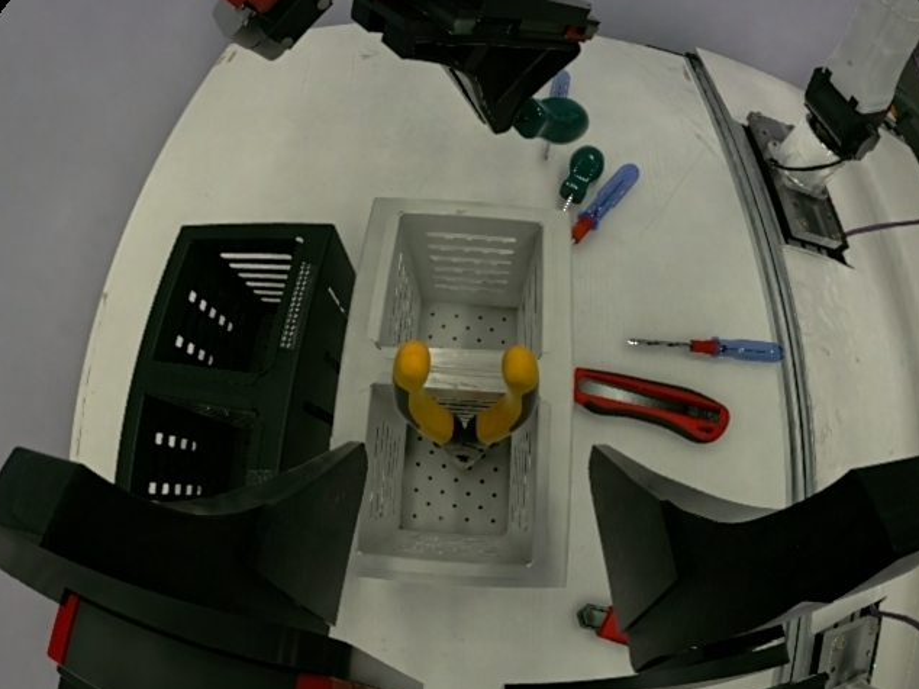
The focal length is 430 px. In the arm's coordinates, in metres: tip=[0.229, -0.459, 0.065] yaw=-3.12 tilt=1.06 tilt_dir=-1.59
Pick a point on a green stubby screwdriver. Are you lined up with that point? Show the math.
Green stubby screwdriver: pixel (584, 174)
Going straight down, the gripper lands at: (470, 463)
Gap right in the image ≈ 0.097 m
Gap up in the image ≈ 0.256 m
Image right, in the arm's axes = (cos(yaw), sin(yaw)) = (cos(-3.12), sin(-3.12)) = (-1.000, -0.022)
Image up, in the arm's axes = (-sin(yaw), cos(yaw)) = (0.022, -1.000)
Move = gap right × image right + gap up × image up = 0.097 × (-1.000, -0.022) + 0.256 × (0.022, -1.000) = (-0.091, -0.258) m
Target = tip + move = (0.229, -0.459) + (-0.091, -0.258) = (0.138, -0.717) m
Distance to move = √((-0.091)² + (-0.258)²) = 0.274 m
Lined up (within 0.02 m)? 0.274 ≥ 0.02, so no
